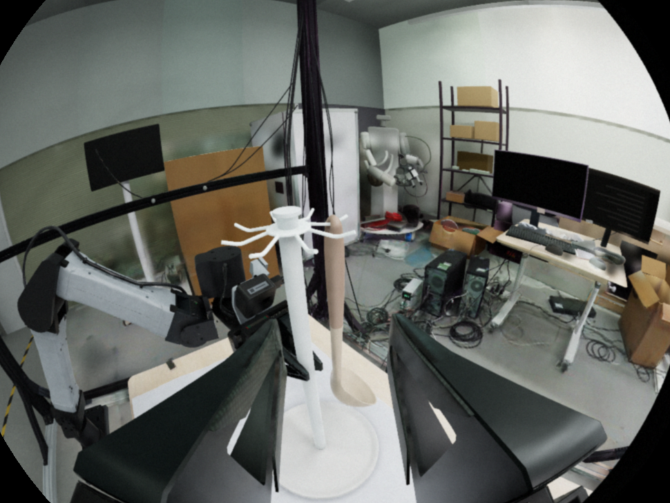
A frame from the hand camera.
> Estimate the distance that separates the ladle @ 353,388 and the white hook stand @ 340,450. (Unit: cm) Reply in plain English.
The estimated distance from the white hook stand @ 340,450 to the ladle @ 353,388 is 13.7 cm.
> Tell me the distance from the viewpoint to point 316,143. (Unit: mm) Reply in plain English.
The camera is separated from point 316,143 by 1315 mm.
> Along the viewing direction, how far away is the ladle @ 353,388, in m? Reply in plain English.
The distance from the camera to the ladle @ 353,388 is 0.379 m.
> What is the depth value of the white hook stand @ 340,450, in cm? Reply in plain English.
The white hook stand @ 340,450 sits 37.4 cm from the camera.
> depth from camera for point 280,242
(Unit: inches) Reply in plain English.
In this image, the depth of point 280,242 is roughly 8.7 in.
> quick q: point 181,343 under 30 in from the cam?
Yes
